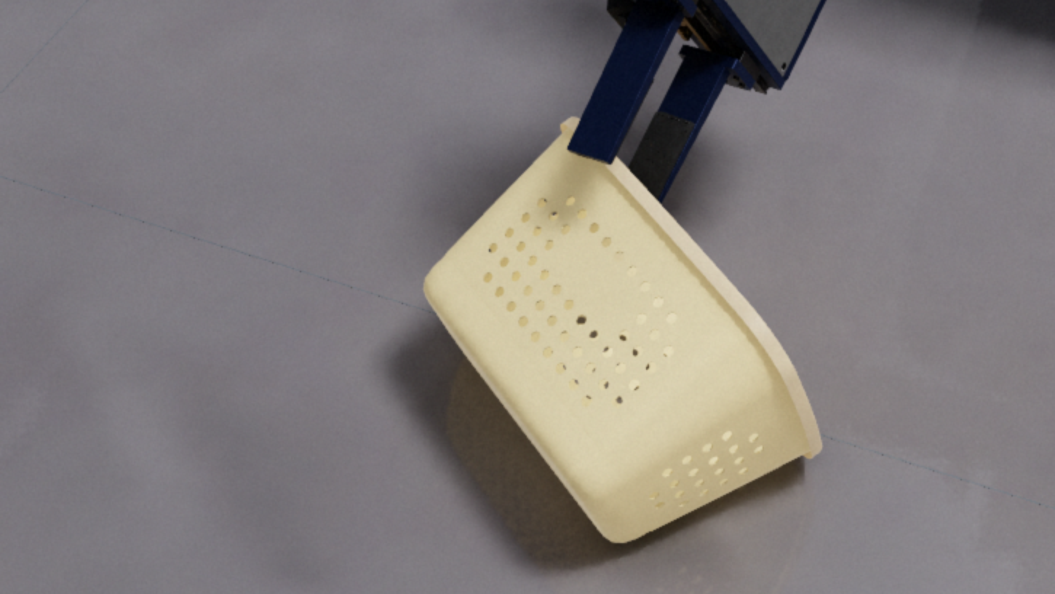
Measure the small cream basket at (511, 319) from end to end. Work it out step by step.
Real size ≈ 20.2 cm
Edges: (504, 193), (731, 491)
Size in pixels = √((731 − 504)² + (491 − 193)²) = 375 px
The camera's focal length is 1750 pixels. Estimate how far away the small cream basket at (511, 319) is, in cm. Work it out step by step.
Distance from the camera = focal length × real size ÷ size in pixels = 1750 × 20.2 ÷ 375 = 94.3 cm
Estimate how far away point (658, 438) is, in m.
0.87
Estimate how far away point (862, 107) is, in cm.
115.2
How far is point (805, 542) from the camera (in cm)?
94.1
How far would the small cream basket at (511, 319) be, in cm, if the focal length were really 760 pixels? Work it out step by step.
Distance from the camera = focal length × real size ÷ size in pixels = 760 × 20.2 ÷ 375 = 40.9 cm
